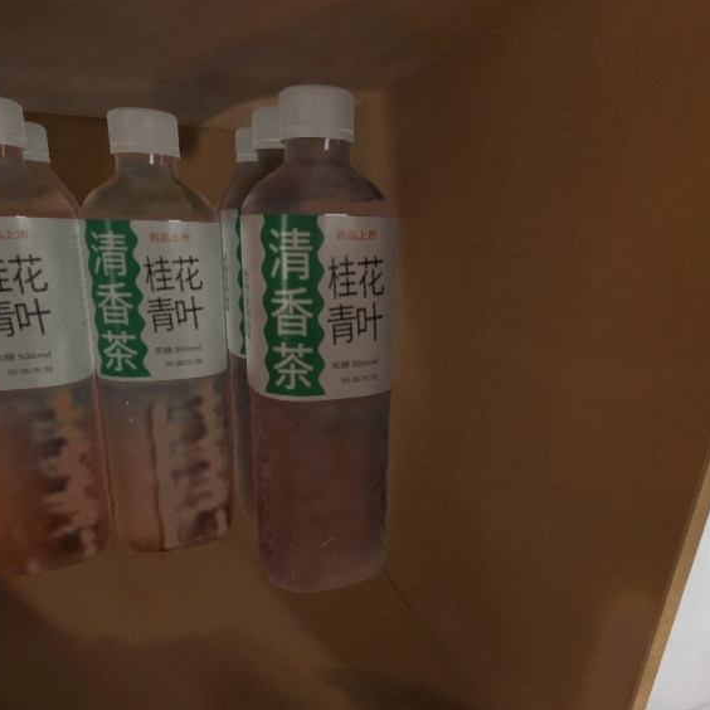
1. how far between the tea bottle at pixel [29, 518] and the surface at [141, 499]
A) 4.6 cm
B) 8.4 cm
A
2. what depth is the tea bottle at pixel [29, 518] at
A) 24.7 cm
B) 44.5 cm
A
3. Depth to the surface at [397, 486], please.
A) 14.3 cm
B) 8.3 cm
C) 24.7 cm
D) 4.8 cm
C
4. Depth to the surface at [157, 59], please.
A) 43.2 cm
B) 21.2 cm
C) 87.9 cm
B
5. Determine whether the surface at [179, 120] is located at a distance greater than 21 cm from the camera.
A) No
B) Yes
B
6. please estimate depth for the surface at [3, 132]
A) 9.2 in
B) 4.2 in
A
